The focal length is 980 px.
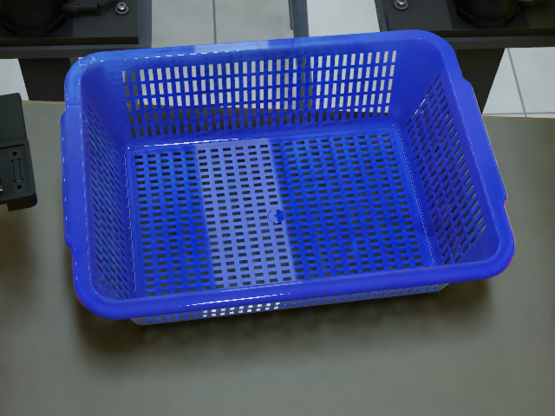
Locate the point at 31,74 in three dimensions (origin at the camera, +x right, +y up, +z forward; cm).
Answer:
(-25.9, 14.1, 102.8)

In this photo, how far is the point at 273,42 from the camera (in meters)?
0.868

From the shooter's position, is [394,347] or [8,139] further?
[394,347]

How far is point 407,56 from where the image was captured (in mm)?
891

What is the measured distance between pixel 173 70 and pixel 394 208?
0.234m

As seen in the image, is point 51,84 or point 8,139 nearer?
point 8,139

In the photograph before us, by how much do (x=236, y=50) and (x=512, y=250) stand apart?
0.972 ft

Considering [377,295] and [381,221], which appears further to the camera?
[381,221]

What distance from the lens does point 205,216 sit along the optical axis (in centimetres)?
87.4

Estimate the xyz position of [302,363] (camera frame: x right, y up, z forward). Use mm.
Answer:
(20, -128, 804)

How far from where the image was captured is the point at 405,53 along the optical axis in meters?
0.888

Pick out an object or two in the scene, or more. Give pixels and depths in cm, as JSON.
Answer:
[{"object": "blue plastic basket", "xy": [100, 123], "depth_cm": 85.9}]

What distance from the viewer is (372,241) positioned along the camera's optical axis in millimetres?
872

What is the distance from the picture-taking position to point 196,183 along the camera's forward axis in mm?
898

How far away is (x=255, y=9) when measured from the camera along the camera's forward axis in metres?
2.040

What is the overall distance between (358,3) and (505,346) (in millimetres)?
1359

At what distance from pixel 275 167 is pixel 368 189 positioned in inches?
3.47

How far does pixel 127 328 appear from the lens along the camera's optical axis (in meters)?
0.814
